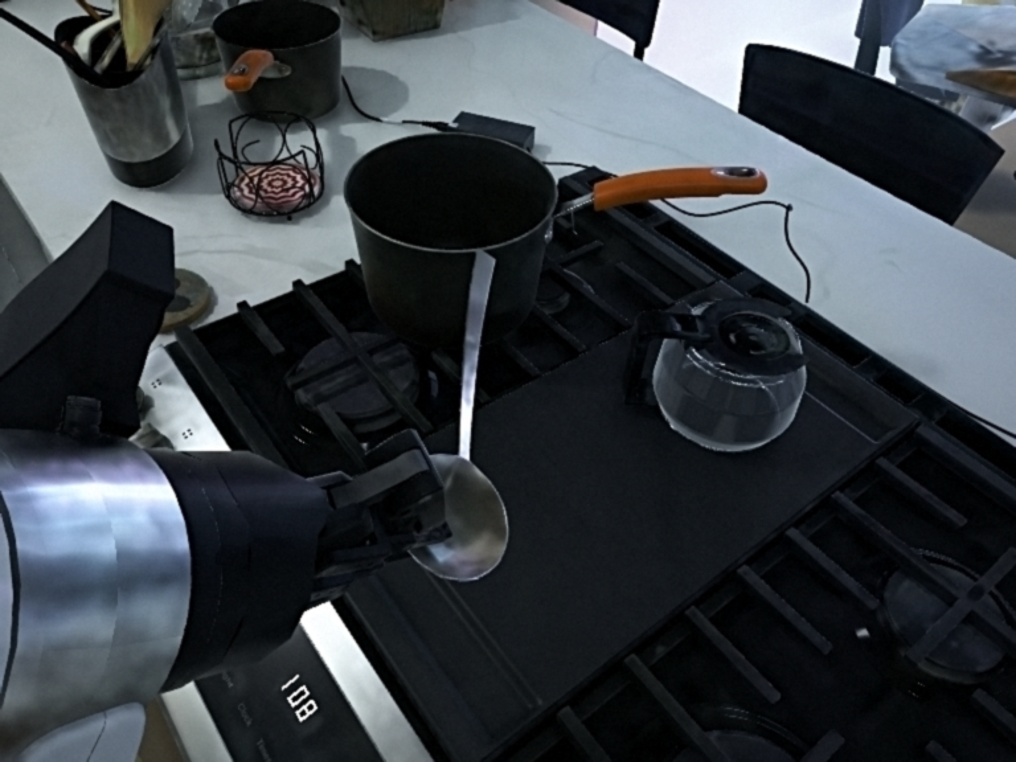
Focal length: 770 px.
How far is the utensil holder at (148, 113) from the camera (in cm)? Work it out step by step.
Real size ≈ 11.2 cm
Edges: (91, 127), (183, 102)
Apparent size = √((183 − 91)² + (127 − 102)²) = 95 px
Depth = focal length × real size / apparent size = 770 × 11.2 / 95 = 90.8 cm
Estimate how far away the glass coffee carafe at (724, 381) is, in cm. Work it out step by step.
Real size ≈ 15.3 cm
Edges: (633, 329), (792, 420)
Apparent size = √((792 − 633)² + (420 − 329)²) = 183 px
Depth = focal length × real size / apparent size = 770 × 15.3 / 183 = 64.4 cm
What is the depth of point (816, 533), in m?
0.67
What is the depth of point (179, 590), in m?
0.20
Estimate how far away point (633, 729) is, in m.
0.55
